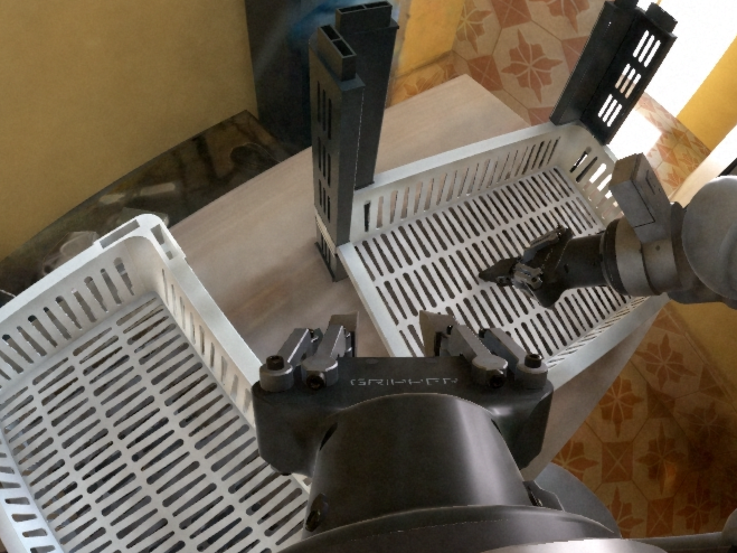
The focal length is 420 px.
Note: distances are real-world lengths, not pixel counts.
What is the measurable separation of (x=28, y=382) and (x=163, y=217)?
575mm

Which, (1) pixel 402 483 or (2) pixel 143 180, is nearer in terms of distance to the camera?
(1) pixel 402 483

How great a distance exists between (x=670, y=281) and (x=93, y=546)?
21.42 inches

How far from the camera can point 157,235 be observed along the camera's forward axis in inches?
13.94

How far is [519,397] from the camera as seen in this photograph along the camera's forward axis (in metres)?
0.111

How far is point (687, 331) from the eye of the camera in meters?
1.002

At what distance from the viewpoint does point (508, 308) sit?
47.8 cm

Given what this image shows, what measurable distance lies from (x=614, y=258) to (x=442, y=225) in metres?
0.254

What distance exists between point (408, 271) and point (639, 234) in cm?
26.8

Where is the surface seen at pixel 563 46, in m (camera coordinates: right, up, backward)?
(0.600, 0.703, -1.049)

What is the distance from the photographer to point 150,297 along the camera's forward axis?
1.287 ft

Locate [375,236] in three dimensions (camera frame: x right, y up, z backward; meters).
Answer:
(0.008, 0.048, -0.504)

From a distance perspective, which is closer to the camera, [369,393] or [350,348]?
[369,393]

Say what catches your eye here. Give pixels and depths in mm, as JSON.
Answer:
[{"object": "white basket", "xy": [133, 244], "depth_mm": 340}, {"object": "black slotted holder", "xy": [612, 52], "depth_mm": 403}]

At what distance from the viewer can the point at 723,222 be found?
0.707ft

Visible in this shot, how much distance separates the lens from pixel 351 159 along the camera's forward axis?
0.288 metres

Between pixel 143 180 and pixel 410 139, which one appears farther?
pixel 143 180

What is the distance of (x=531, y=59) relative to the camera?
1.174 meters
